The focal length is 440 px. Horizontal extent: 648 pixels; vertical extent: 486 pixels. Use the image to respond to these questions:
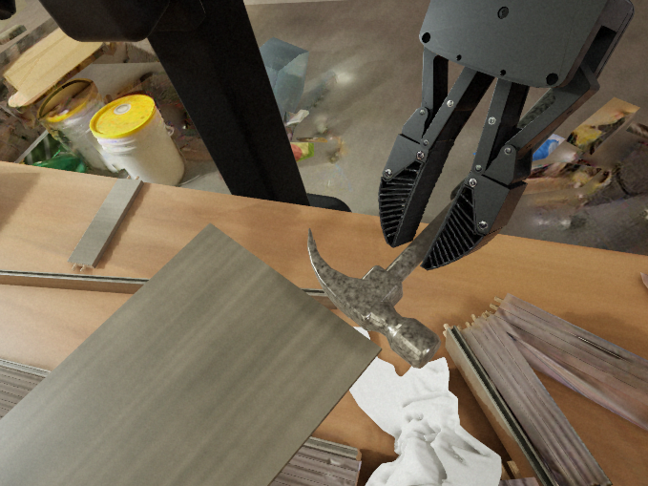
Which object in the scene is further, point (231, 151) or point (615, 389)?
point (231, 151)

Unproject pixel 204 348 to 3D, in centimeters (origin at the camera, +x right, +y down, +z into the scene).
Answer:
(-10.4, 9.1, 37.4)

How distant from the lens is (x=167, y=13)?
75.2 cm

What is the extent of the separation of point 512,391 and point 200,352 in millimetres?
341

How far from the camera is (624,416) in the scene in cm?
51.2

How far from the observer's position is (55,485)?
0.328m

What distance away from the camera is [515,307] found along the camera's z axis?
1.797 ft

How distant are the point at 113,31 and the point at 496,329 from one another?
0.687m

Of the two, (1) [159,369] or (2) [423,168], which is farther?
(1) [159,369]

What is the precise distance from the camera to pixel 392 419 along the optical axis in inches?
21.63

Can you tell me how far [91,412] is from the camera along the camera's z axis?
14.11 inches

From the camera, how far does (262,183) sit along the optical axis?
1152 mm

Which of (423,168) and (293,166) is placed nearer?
(423,168)

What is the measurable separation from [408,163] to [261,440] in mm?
223

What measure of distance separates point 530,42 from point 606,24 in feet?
0.103

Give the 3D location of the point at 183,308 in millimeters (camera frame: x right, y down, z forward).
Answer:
(-131, 61, 400)

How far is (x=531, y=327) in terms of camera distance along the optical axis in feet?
1.744

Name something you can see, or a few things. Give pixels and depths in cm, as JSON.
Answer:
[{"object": "short grey plank", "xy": [105, 233], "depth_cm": 81.8}, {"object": "flat panel", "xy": [154, 386], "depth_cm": 36.2}, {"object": "white cloth", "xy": [436, 437], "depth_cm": 46.3}, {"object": "white bucket", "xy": [143, 145], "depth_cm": 192.7}]
